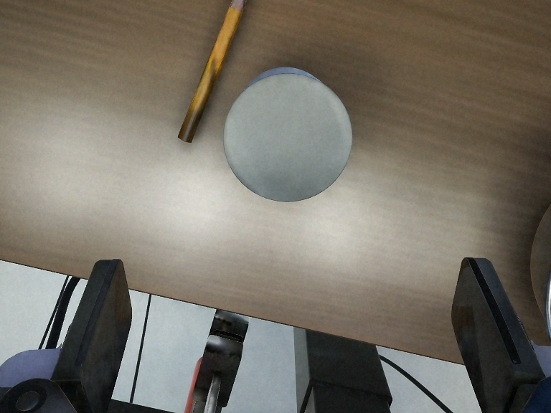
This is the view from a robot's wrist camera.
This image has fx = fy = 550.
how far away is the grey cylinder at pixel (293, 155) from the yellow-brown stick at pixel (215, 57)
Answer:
71 millimeters
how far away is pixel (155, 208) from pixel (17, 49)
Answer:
90 millimeters
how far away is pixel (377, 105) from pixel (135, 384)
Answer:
469 millimeters
